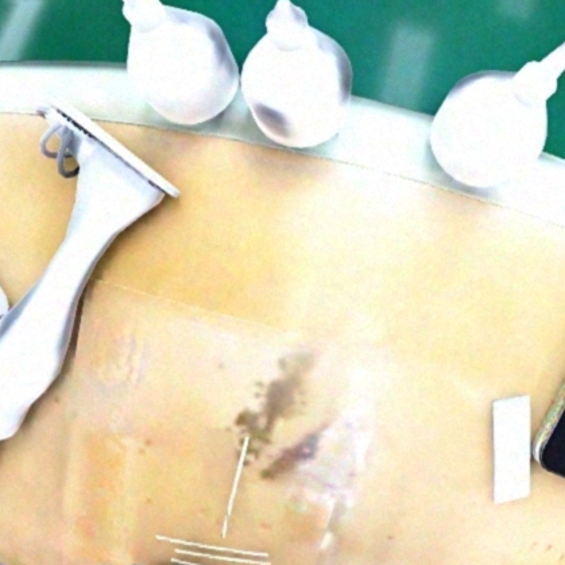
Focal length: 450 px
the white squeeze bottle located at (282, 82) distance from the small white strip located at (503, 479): 210mm
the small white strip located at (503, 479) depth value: 192mm
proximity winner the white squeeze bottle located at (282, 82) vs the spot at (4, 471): The white squeeze bottle located at (282, 82)
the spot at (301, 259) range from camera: 207mm
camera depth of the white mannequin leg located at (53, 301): 193mm
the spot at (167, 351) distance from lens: 213mm
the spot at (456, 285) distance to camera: 199mm
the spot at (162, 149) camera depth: 215mm
